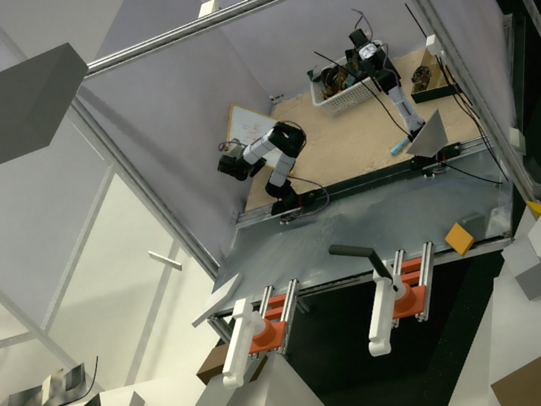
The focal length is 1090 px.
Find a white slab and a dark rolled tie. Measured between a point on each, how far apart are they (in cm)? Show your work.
White slab: at (225, 292), depth ~ 403.9 cm
Dark rolled tie: at (423, 79), depth ~ 424.3 cm
Gap across the image ~ 111.8 cm
Depth gap = 424.3 - 403.9 = 20.4 cm
Straight-line distance = sqrt(gap across the image**2 + depth gap**2) = sqrt(111.8**2 + 20.4**2) = 113.6 cm
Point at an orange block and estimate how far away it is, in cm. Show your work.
Position in the image: (456, 242)
Opposite edges: (452, 247), (466, 231)
Apparent size = sqrt((466 - 452)**2 + (247 - 231)**2) = 21 px
Real size ~ 7.1 cm
Distance = focal length * real size / apparent size = 1090 * 7.1 / 21 = 368.5 cm
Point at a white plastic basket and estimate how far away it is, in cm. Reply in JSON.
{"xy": [317, 95], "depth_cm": 458.5}
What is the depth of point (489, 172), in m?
3.740
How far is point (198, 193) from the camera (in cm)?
420.4
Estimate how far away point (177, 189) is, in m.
4.093
